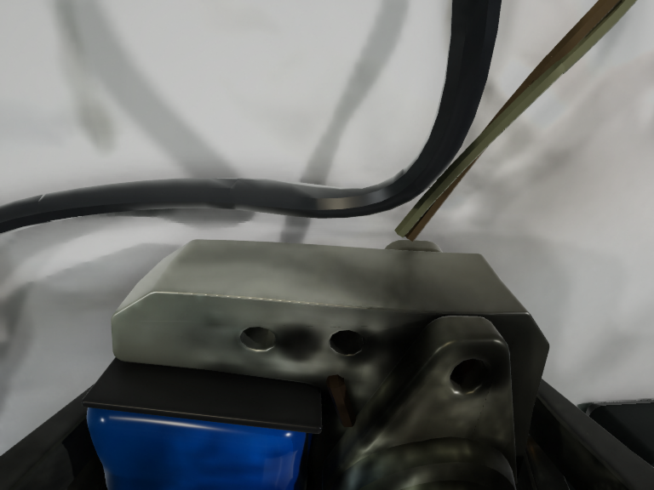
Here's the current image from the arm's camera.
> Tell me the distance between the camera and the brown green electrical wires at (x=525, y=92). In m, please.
0.062
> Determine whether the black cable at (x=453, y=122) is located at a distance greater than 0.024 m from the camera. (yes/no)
yes
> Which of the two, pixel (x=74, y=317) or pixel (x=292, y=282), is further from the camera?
pixel (x=74, y=317)
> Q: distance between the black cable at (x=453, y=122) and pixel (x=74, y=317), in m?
0.093
